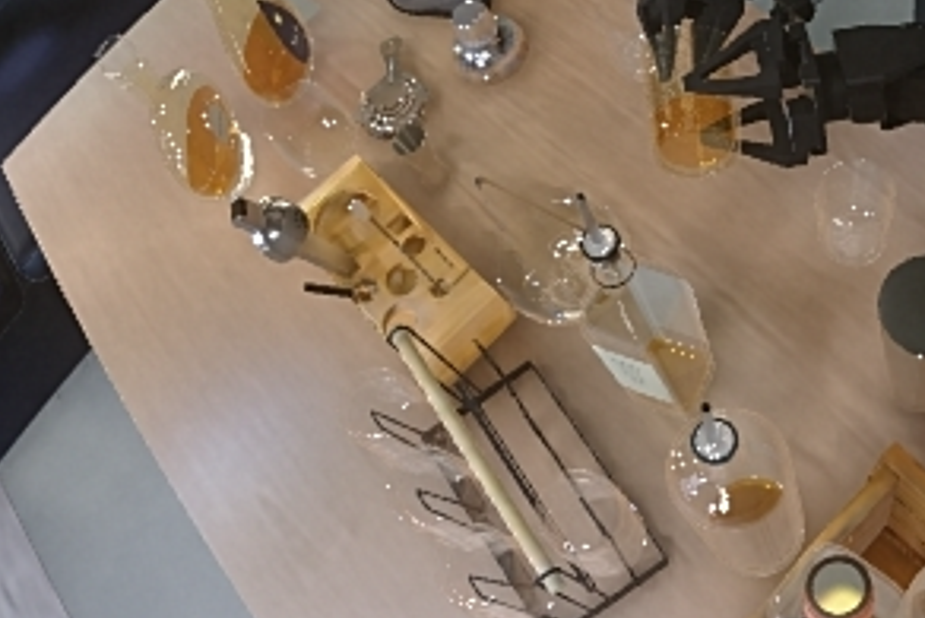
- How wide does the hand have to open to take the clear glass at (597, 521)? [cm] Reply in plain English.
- roughly 5.9 centimeters
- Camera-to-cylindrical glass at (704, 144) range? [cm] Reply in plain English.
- Its depth is about 69.8 centimeters.
